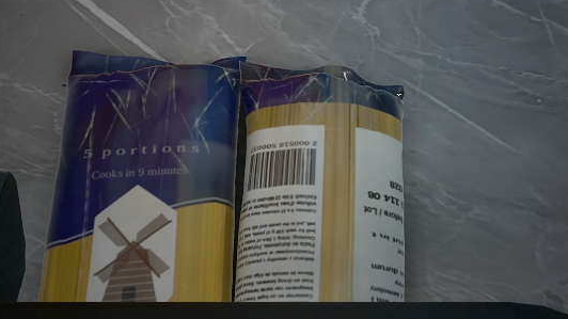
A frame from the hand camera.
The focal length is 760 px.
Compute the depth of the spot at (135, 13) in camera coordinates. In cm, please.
Around 39.1 cm.

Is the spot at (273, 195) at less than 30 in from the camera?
Yep.

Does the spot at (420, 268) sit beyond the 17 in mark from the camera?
Nope.

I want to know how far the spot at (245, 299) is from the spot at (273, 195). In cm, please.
Around 4.2 cm.

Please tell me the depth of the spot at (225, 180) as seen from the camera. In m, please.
Around 0.313 m.

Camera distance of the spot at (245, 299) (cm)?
Around 28.2 cm.

